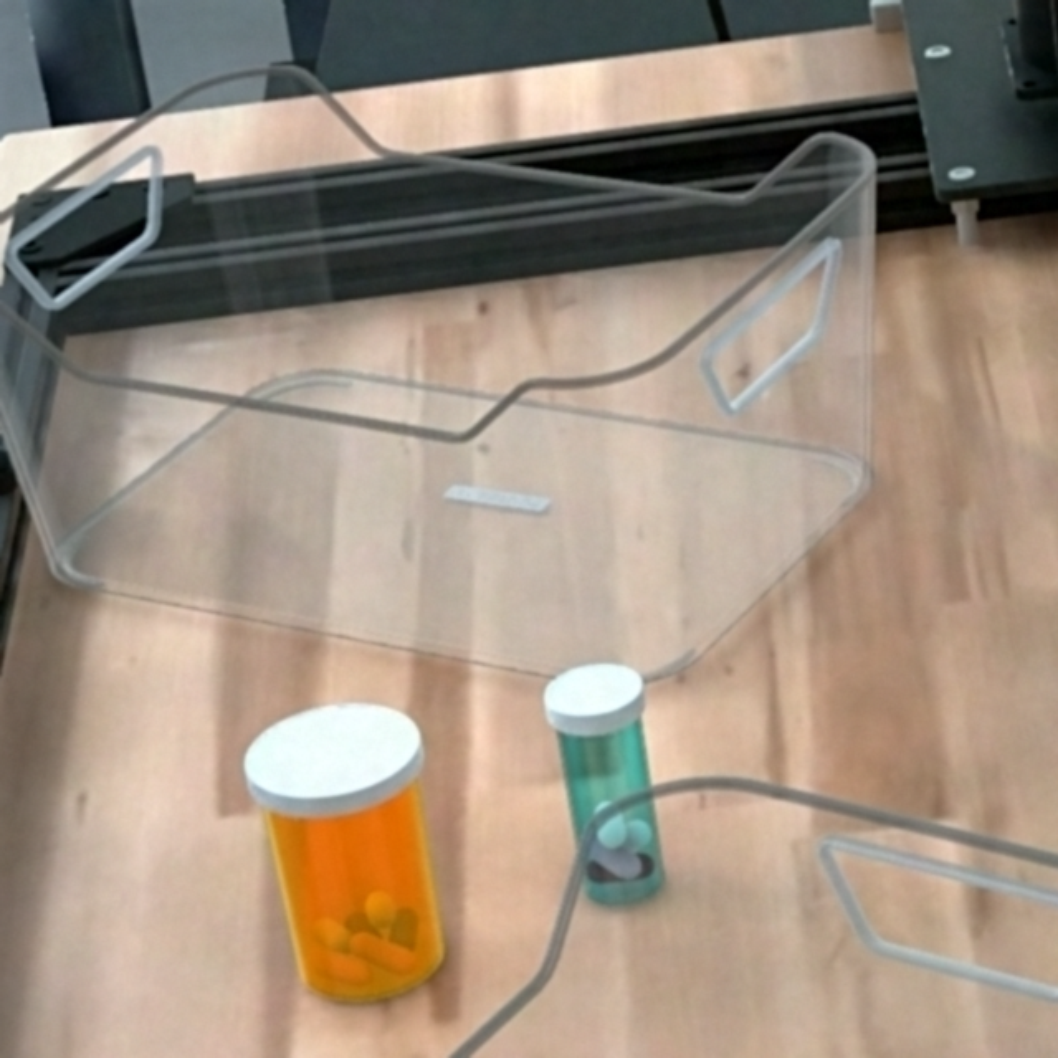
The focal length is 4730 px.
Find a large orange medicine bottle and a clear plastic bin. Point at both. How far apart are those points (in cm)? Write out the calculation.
Large orange medicine bottle: at (387, 886), depth: about 122.6 cm
Clear plastic bin: at (528, 511), depth: about 133.8 cm
Offset across the image: about 10.2 cm
Depth offset = 133.8 - 122.6 = 11.2 cm
Straight-line distance = sqrt(offset across the image^2 + depth offset^2) = sqrt(10.2^2 + 11.2^2) = 15.1 cm
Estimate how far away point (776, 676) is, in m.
1.366
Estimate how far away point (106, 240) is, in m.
1.631
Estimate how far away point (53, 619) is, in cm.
144.4
